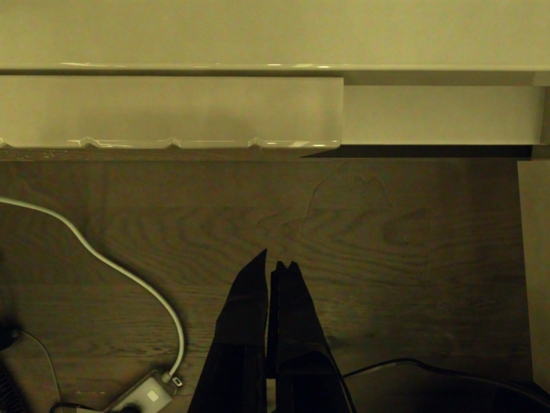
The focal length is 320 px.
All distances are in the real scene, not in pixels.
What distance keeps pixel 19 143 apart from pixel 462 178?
0.57 metres

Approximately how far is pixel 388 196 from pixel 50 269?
57.4 cm

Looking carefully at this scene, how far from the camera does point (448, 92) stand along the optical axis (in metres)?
0.35

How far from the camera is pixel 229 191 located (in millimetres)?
516

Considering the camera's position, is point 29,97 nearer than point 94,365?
Yes

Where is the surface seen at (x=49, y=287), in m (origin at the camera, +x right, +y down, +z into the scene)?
(-0.380, 0.136, 0.533)

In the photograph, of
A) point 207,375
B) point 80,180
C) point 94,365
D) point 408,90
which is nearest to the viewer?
point 207,375

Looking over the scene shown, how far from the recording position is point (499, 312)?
0.55m

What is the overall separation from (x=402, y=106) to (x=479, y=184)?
266 mm

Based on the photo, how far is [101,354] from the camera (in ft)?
1.80

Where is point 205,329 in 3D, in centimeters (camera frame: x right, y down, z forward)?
(-11.9, 21.1, 54.6)

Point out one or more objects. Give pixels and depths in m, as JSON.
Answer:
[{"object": "cabinet door", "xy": [262, 132], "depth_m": 0.080}, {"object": "white power strip", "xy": [152, 401], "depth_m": 0.526}, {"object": "white power cable", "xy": [151, 290], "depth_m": 0.518}]

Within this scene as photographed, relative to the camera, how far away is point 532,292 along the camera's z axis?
39.6 cm

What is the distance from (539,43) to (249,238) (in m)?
0.47

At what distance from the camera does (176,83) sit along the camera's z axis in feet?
0.26

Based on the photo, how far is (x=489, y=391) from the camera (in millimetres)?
569

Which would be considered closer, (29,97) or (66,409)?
(29,97)

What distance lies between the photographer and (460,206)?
0.52m
